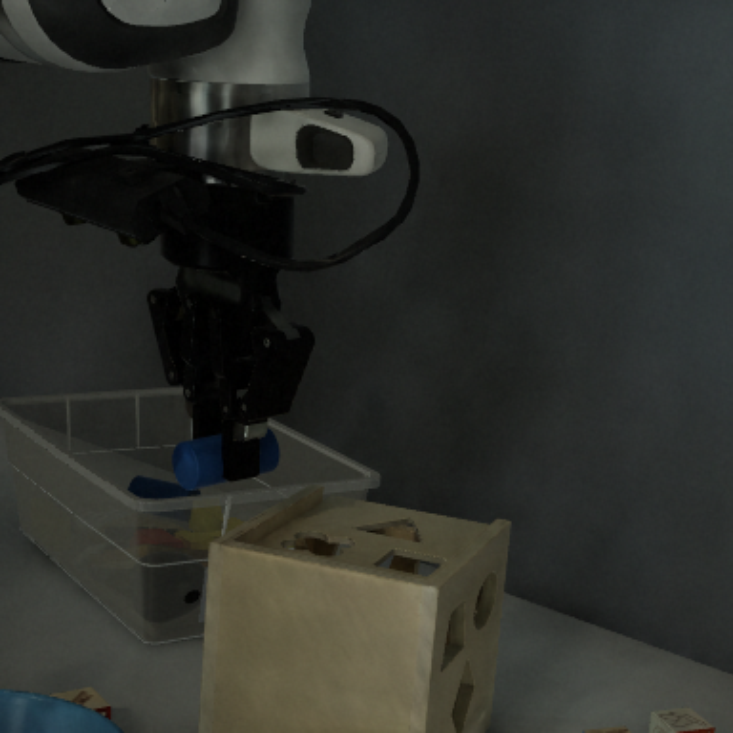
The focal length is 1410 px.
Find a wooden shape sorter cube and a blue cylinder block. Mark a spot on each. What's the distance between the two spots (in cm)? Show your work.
Wooden shape sorter cube: pixel (323, 636), depth ≈ 79.9 cm
Blue cylinder block: pixel (189, 472), depth ≈ 81.7 cm
Difference in the image plane ≈ 12.1 cm
Depth difference = 81.7 − 79.9 = 1.8 cm
Straight-line distance = √(difference in the image plane² + depth difference²) = √(12.1² + 1.8²) = 12.2 cm
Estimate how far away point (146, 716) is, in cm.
90.0
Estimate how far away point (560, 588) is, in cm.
114.5
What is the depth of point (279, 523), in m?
0.88
